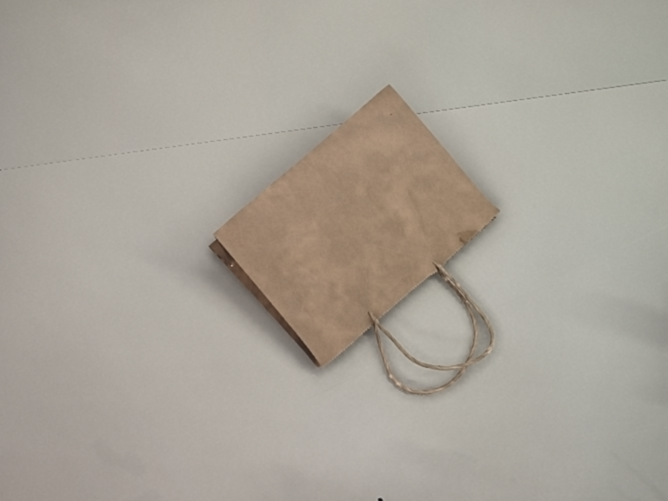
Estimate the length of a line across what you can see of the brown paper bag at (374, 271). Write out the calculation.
Physical size ≈ 20.9 cm
Edges: (295, 341), (475, 185)
Size in pixels = sqrt((475 - 295)^2 + (341 - 185)^2) = 238 px
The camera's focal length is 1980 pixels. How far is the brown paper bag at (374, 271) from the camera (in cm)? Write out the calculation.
Depth = focal length * physical size / size in pixels = 1980 * 20.9 / 238 = 173.9 cm
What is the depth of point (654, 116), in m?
1.775
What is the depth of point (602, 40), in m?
1.797
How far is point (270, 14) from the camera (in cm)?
181.7
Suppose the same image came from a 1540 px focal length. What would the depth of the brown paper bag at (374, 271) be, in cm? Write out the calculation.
Depth = focal length * physical size / size in pixels = 1540 * 20.9 / 238 = 135.2 cm
